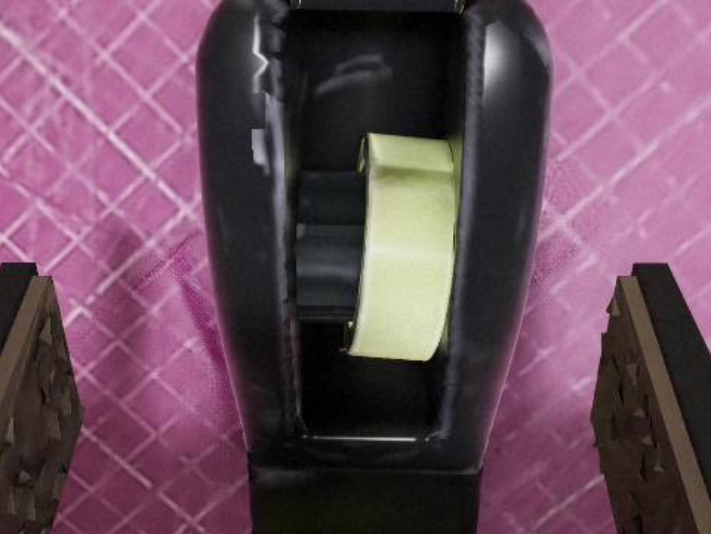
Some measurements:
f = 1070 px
Q1. Quick one: the point at 265,528 or the point at 451,221, which is farther out from the camera?
A1. point at 265,528

Q2. Which has the larger depth value, the point at 455,8 or the point at 51,183?
A2. point at 51,183

Q3. I want to know how far the point at 265,528 is from the point at 288,83. I need it in inches.
A3. 3.1

Q4. depth from camera for the point at 634,159
I need it in inches.
A4. 7.8

Q5. The point at 288,83 nearer to the lens than the point at 91,331?
A5. Yes.

